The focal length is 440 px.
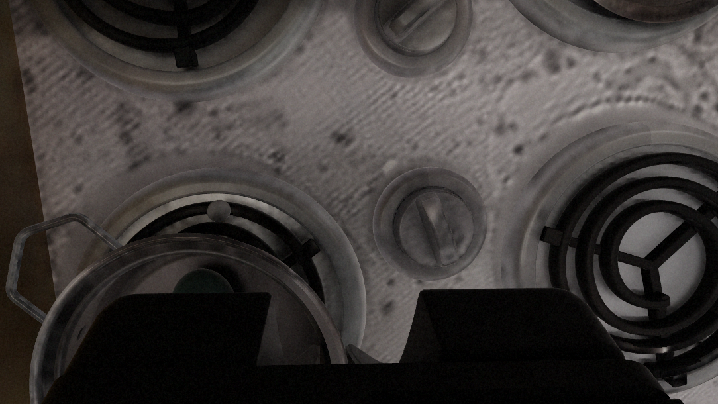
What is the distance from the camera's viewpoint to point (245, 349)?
4.5 cm

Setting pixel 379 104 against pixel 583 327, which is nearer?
pixel 583 327

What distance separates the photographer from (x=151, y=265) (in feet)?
0.532

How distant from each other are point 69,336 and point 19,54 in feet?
0.442

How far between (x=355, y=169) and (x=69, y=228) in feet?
0.445

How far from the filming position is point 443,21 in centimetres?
19.5

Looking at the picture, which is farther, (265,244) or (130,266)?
(265,244)

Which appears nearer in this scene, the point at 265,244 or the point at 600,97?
the point at 265,244

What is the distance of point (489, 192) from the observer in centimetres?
21.5

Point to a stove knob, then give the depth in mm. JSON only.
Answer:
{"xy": [445, 234], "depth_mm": 193}

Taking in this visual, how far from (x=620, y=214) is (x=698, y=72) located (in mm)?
80

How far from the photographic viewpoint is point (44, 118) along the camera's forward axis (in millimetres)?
194

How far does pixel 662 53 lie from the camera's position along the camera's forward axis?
217 millimetres

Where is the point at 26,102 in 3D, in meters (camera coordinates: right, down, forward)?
(-0.151, -0.045, 0.192)

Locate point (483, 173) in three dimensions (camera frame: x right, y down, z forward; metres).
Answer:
(0.059, -0.013, 0.214)

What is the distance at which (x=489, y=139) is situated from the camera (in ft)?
0.698

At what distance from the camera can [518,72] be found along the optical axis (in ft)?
0.694

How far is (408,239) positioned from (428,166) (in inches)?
1.43
